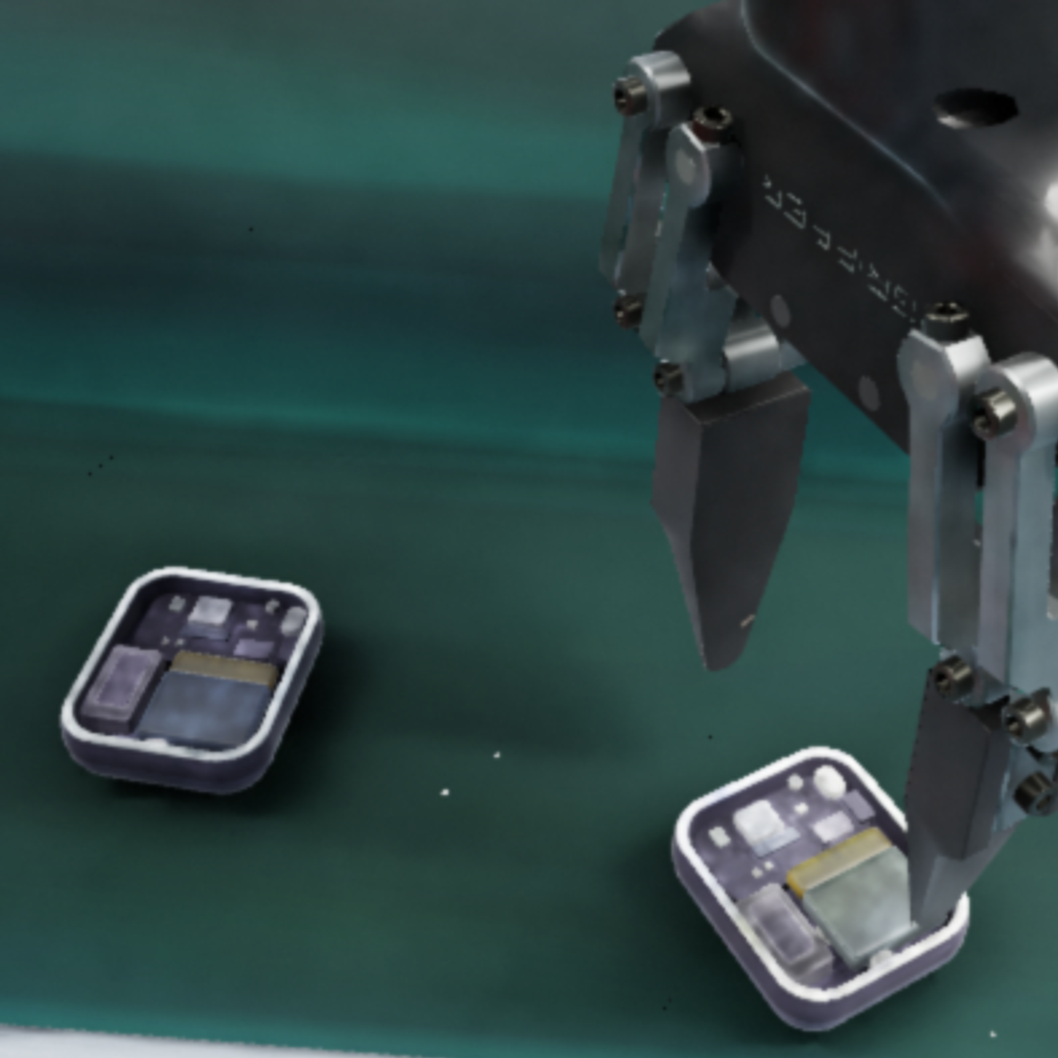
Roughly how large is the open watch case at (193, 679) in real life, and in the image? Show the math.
True span ≈ 3.9 cm
Edges: (86, 663), (297, 695)
Span in the image = √((297 − 86)² + (695 − 663)²) = 213 px
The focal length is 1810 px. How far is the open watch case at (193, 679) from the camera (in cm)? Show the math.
Distance from the camera = focal length × true span ÷ span in the image = 1810 × 3.9 ÷ 213 = 33.1 cm
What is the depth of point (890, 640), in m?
0.368
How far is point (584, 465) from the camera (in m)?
0.406
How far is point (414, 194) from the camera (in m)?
0.492
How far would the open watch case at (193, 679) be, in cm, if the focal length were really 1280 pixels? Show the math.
Distance from the camera = focal length × true span ÷ span in the image = 1280 × 3.9 ÷ 213 = 23.4 cm
